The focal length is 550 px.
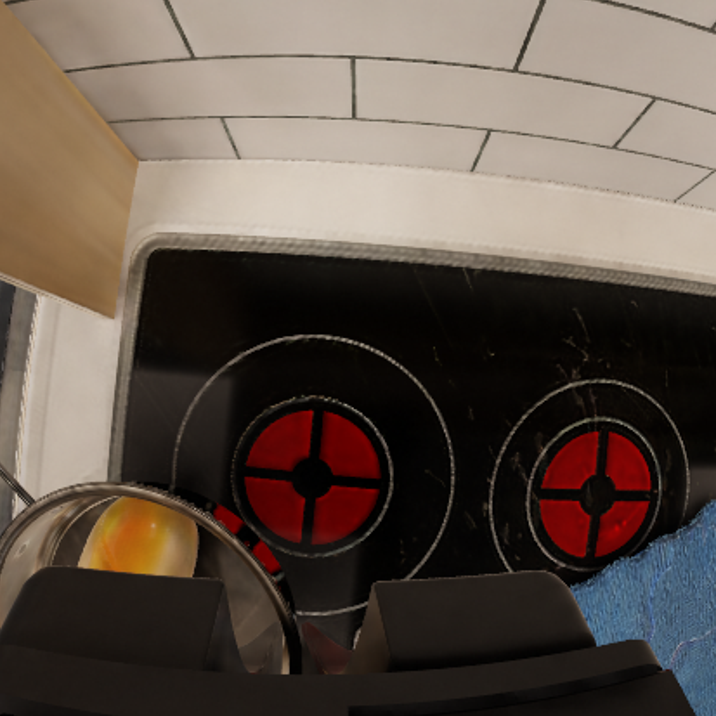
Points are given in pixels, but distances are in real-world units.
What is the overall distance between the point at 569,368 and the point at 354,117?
12.5 centimetres

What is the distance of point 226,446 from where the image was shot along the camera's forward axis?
0.666 ft

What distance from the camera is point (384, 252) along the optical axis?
0.211 metres

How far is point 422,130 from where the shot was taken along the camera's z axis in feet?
0.622

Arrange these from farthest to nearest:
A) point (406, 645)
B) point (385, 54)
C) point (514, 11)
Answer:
1. point (385, 54)
2. point (514, 11)
3. point (406, 645)

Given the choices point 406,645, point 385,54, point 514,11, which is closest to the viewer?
point 406,645

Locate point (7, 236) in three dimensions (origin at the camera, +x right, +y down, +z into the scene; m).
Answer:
(-0.100, -0.036, 0.133)

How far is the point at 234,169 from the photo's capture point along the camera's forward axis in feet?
0.721

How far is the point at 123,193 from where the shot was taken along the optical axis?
0.209m

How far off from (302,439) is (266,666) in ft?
0.386

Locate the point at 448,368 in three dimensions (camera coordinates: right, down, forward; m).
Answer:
(0.034, 0.004, 0.207)

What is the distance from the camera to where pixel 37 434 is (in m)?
0.207

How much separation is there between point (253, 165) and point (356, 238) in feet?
0.179

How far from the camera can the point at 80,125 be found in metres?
0.165

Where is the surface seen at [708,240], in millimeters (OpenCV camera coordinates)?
(165, -53, 218)

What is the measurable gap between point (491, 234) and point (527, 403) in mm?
69

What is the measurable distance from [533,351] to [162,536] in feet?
0.489

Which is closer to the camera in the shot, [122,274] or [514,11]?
[514,11]

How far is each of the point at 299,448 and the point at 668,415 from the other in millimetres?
152

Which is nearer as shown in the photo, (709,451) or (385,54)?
(385,54)

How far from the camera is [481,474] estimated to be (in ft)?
0.664

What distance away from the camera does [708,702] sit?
18.3cm

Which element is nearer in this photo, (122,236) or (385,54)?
(385,54)
